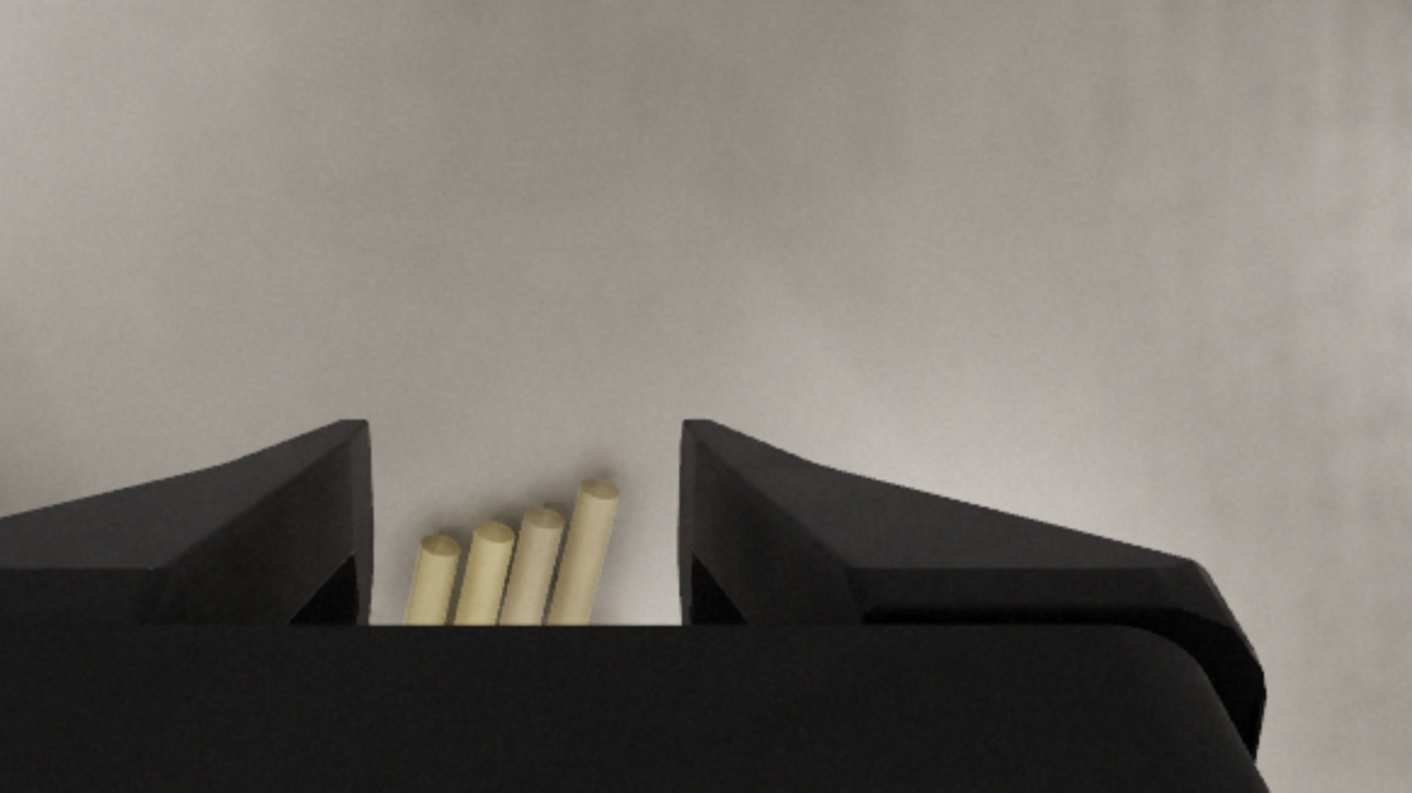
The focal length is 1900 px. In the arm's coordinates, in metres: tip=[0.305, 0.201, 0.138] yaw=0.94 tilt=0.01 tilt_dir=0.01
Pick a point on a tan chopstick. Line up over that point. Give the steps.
Tan chopstick: at (537, 561)
Where the gripper would land: (526, 206)
Offset right in the picture ~ 0.000 m
Offset up in the picture ~ -0.048 m
Picture right, in the arm's axes = (cos(yaw), sin(yaw)) = (cos(0.94), sin(0.94)) = (0.590, 0.808)
Picture up, in the arm's axes = (-sin(yaw), cos(yaw)) = (-0.808, 0.590)
Move = offset right * picture right + offset up * picture up = 0.000 * (0.590, 0.808) + (-0.048) * (-0.808, 0.590) = (0.039, -0.028) m
Target = tip + move = (0.305, 0.201) + (0.039, -0.028) = (0.344, 0.173) m
Distance to move = sqrt(0.039**2 + (-0.028)**2) = 0.048 m
Lined up before moving (within 0.02 m)? 0.048 >= 0.02, so no
